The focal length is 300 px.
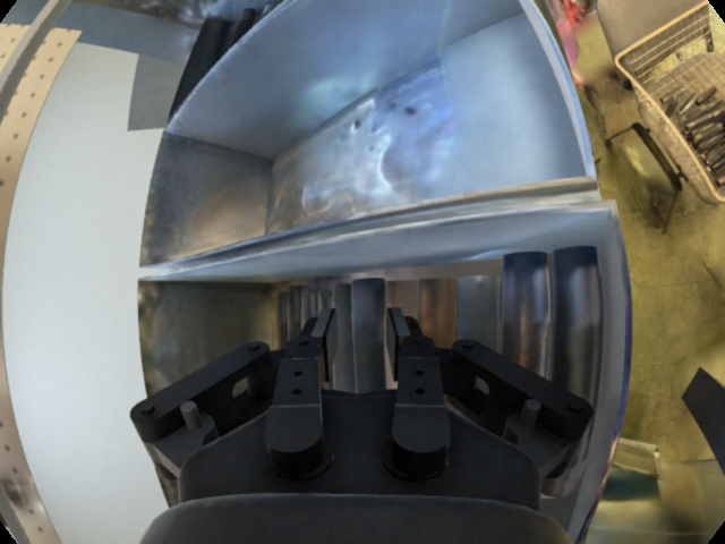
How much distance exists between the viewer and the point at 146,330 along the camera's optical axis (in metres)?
0.213

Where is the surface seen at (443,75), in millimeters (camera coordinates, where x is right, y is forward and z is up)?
(48, 148, 115)

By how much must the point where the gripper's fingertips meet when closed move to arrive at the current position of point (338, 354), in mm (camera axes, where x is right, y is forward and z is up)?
(-15, 31, -21)

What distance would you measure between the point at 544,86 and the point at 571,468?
0.162 meters

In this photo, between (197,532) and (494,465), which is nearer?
(197,532)

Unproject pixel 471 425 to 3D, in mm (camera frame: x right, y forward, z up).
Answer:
(27, 66, -39)

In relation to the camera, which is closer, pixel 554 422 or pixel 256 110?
pixel 554 422

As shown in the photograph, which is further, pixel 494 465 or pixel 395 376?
pixel 395 376

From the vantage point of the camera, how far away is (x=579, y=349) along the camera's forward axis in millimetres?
85

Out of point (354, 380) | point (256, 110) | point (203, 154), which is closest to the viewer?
point (354, 380)

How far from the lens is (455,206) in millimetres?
67

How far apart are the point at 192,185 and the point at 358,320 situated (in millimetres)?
213

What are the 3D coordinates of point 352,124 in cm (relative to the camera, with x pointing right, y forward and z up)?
(-0.7, 20.8, 11.0)

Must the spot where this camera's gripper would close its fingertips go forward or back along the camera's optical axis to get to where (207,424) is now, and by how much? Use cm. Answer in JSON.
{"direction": "back", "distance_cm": 7.8}

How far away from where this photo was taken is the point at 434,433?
54 mm

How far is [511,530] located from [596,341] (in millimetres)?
93

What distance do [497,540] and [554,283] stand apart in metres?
0.102

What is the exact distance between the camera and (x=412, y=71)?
16.6 cm

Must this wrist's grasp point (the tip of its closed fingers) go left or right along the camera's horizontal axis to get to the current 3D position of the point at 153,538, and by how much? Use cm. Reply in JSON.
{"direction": "left", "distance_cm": 2.4}

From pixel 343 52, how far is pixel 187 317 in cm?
24.7

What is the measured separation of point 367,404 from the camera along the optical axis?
77 mm

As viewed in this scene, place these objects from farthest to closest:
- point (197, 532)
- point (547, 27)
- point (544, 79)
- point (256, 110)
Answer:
point (256, 110), point (544, 79), point (547, 27), point (197, 532)

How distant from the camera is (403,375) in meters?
0.080

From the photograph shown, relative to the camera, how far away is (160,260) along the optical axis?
0.228m

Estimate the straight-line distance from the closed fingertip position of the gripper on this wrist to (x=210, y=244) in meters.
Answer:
0.191

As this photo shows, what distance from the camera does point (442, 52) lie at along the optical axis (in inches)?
5.84

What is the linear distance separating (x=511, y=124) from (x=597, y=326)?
0.314 feet
